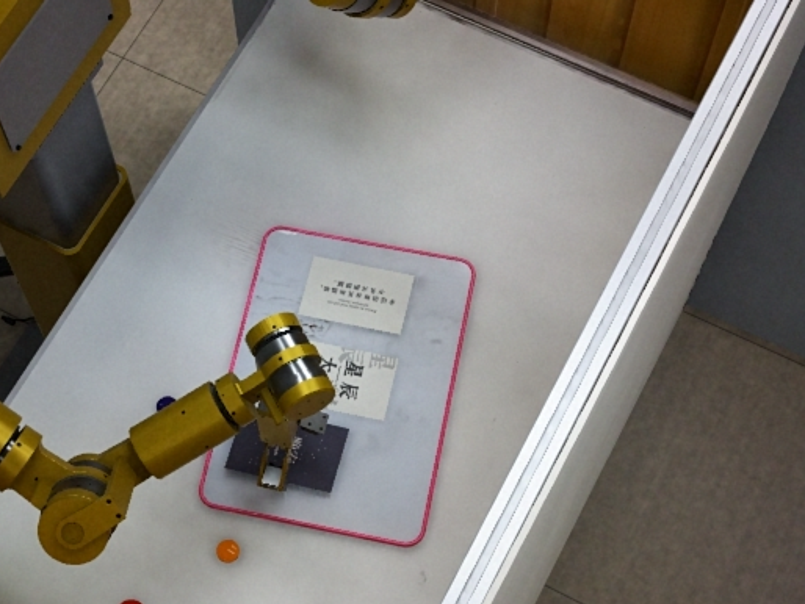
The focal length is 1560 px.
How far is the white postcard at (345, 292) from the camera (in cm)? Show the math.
Physical span ~ 14.3 cm
Edges: (305, 285), (407, 305)
Apparent span = sqrt((407 - 305)**2 + (305 - 285)**2) = 104 px
Depth = focal length * physical span / apparent span = 1560 * 14.3 / 104 = 214.5 cm
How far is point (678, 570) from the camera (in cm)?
274.2
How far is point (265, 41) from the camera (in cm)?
233.1
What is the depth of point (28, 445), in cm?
164.1
